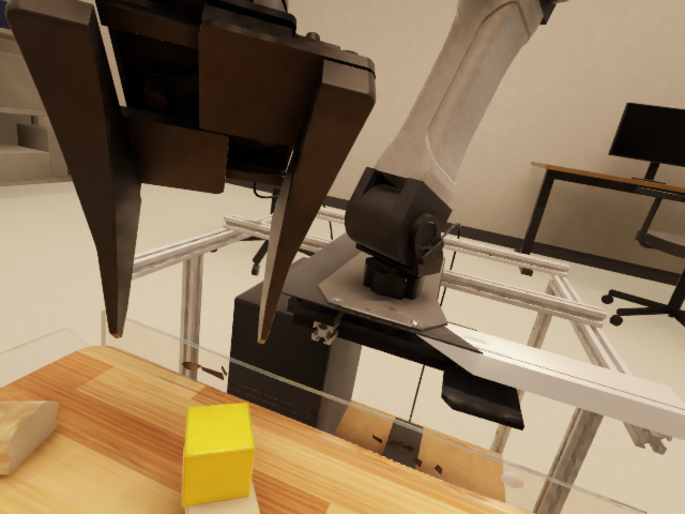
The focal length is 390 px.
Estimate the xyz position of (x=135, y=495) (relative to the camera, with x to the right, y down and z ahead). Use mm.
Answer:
(-106, 122, 201)

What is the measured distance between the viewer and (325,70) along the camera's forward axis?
0.132m

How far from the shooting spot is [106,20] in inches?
4.99

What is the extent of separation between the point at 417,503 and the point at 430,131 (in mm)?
276

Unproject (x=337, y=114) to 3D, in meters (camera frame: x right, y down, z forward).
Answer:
(-0.002, -0.051, 0.139)

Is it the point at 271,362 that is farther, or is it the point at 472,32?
the point at 271,362

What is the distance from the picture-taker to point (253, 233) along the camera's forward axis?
23.71 inches

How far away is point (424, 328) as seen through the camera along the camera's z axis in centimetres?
32.4

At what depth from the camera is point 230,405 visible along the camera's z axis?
19.0 cm

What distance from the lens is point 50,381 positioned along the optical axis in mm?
267

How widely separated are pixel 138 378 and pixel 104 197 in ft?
0.618

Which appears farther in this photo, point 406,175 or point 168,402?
point 406,175

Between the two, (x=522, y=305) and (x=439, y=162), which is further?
(x=522, y=305)

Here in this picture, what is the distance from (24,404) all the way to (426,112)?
1.137ft

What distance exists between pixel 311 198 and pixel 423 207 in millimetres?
191

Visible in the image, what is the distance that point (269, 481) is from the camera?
0.726 ft

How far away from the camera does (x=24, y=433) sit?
204mm

